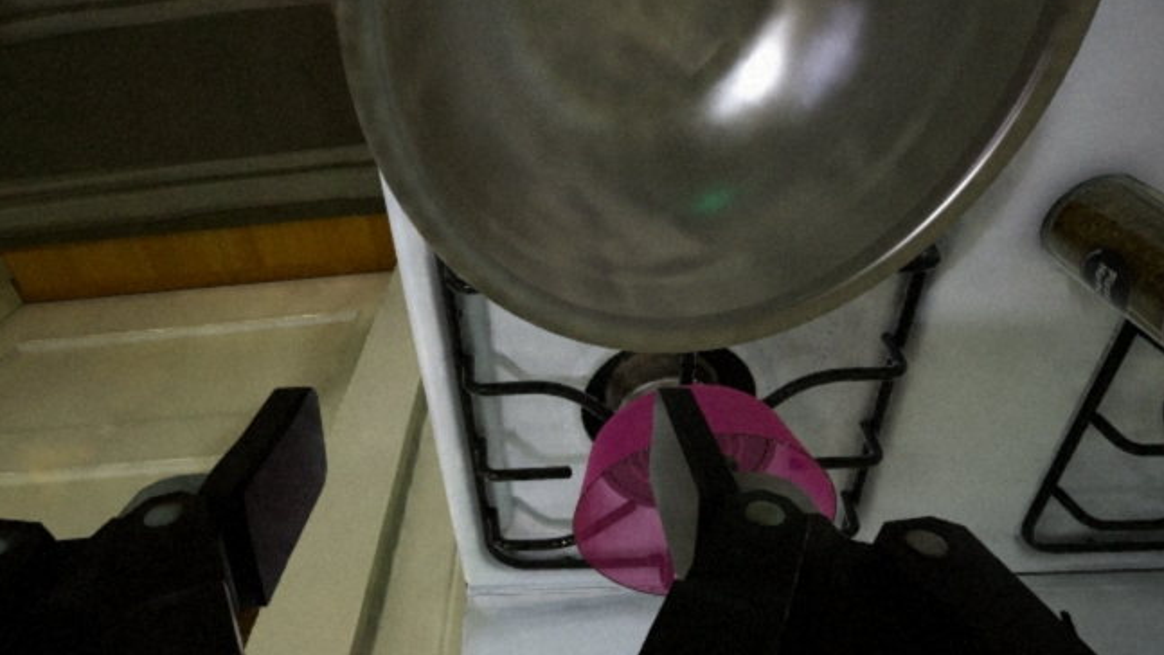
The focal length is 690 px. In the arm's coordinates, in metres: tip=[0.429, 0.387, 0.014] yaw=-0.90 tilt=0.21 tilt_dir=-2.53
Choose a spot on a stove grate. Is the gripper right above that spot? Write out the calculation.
Stove grate: pixel (1091, 405)
Going straight down, the gripper lands at: (500, 295)
Error right in the picture ≈ 0.305 m
Error up in the picture ≈ -0.142 m
Picture right, in the arm's axes = (cos(yaw), sin(yaw)) = (cos(-0.90), sin(-0.90)) = (0.622, -0.783)
Picture up, in the arm's axes = (-sin(yaw), cos(yaw)) = (0.783, 0.622)
Move = error right × picture right + error up × picture up = 0.305 × (0.622, -0.783) + (-0.142) × (0.783, 0.622) = (0.079, -0.327) m
Target = tip + move = (0.429, 0.387) + (0.079, -0.327) = (0.508, 0.060) m
Distance to move = √(0.079² + (-0.327)²) = 0.336 m
Lined up (within 0.02 m)? 0.336 ≥ 0.02, so no
